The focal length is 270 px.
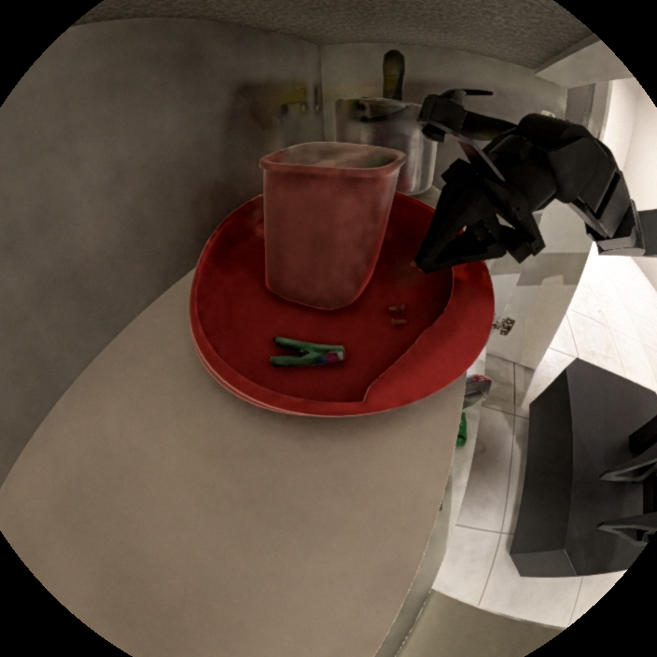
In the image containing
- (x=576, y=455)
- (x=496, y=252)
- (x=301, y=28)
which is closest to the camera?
(x=496, y=252)

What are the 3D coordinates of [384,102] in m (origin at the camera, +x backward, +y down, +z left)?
(-0.270, -0.308, -0.076)

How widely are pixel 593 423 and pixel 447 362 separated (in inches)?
26.62

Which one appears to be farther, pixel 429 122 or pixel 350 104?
pixel 350 104

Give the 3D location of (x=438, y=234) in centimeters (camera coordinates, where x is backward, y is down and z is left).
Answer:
(-20.0, -7.7, -9.1)

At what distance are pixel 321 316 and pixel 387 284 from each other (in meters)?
0.089

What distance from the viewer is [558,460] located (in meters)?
0.423

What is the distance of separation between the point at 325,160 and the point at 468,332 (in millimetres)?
261

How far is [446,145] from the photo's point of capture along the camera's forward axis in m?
0.411

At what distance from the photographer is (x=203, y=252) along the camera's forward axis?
257 mm

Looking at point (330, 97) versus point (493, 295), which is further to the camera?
point (330, 97)

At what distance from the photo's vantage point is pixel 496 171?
5.73 inches

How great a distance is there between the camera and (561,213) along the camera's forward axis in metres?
0.548

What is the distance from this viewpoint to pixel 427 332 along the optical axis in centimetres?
18.8

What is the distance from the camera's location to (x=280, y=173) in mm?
209

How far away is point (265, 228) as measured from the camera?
0.250 m

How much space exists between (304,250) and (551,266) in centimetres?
84.9
